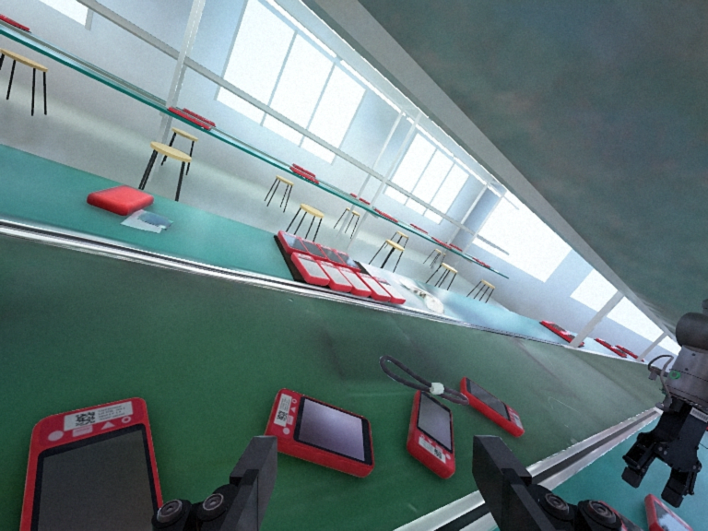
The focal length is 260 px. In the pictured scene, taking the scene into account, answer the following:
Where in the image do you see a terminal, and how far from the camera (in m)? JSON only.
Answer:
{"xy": [437, 423], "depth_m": 0.386}

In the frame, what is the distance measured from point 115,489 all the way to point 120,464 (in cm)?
1.6

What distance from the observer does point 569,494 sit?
43.2 cm

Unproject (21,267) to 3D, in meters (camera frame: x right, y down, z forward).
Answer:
(-0.384, 0.003, 0.305)

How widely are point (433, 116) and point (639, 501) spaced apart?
848mm

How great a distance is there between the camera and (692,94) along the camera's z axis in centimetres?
23.8

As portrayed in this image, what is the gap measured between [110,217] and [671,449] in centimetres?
98.4

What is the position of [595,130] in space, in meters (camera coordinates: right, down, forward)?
(0.325, -0.182, 0.356)

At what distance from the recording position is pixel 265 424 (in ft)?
0.930

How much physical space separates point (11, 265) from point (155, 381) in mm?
225

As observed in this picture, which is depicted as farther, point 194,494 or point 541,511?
point 194,494

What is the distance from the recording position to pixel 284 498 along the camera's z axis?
23.3cm

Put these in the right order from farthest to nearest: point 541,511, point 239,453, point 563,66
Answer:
point 563,66 → point 239,453 → point 541,511

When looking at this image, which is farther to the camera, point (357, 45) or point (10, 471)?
point (357, 45)

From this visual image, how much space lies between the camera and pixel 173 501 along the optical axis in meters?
0.067

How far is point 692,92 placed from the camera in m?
0.236

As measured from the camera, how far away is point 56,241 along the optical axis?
1.182 feet

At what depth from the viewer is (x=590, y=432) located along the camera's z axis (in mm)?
679
